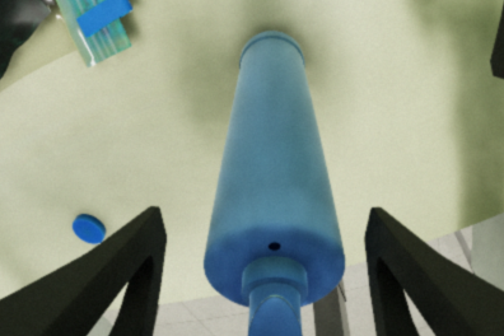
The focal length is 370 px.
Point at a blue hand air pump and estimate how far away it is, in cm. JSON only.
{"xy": [284, 262], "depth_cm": 9.3}
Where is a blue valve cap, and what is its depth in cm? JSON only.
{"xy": [83, 229], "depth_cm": 34.0}
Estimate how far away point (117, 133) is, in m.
0.293
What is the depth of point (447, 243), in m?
1.410
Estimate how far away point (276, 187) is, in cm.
10.2
